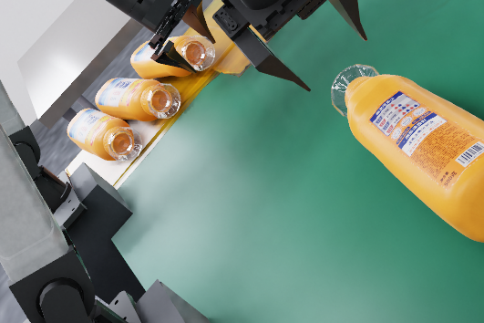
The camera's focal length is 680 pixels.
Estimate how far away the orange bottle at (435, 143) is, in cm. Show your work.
Physical size ~ 8.4 cm
Opposite edges: (401, 182), (465, 110)
Size in pixels = sqrt((465 - 401)**2 + (182 - 110)**2) = 96 px
Depth = focal length * physical size / size in pixels = 680 * 8.4 / 96 = 59.5 cm
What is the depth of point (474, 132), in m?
0.553
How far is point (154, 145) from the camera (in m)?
1.233
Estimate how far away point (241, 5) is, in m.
0.685
